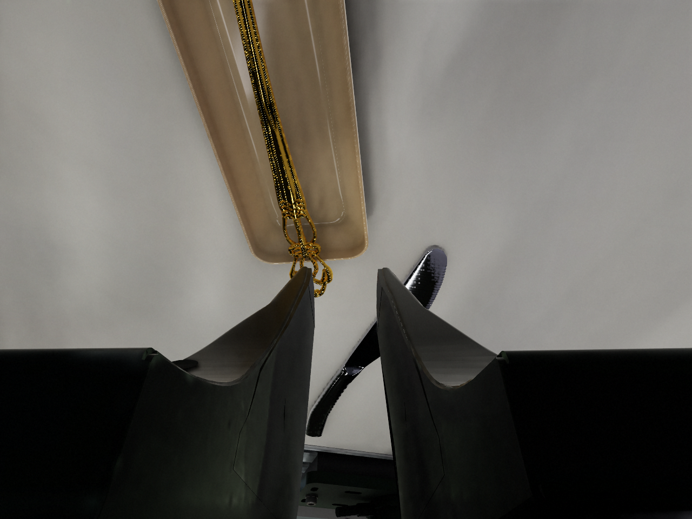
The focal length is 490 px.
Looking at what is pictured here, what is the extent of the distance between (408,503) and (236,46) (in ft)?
0.459

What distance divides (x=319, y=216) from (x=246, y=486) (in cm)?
15.6

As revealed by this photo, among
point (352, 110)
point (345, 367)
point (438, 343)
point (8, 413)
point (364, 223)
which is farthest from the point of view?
point (345, 367)

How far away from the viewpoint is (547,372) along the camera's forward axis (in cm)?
3.4

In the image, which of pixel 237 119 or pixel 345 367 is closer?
pixel 237 119

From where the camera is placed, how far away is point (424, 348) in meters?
0.086

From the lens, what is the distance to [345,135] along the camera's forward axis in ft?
0.581

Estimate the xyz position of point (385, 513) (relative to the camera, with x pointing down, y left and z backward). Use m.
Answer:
(0.225, -0.035, -0.433)

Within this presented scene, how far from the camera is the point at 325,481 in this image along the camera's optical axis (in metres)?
0.420

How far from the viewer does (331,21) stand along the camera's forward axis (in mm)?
147

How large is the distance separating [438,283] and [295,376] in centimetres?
15.2

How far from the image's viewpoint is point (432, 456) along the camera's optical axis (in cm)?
6.6

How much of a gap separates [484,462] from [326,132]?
0.156m

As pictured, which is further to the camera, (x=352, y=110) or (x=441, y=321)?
(x=352, y=110)

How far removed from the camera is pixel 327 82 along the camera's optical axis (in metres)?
0.166

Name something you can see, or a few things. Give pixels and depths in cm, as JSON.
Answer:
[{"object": "gold utensil", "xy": [288, 200], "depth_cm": 18.1}, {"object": "silver knife", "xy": [363, 352], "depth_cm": 30.0}]

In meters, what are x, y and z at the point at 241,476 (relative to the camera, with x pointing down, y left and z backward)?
(0.028, 0.013, -0.063)

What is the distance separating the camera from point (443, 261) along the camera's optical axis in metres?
0.238
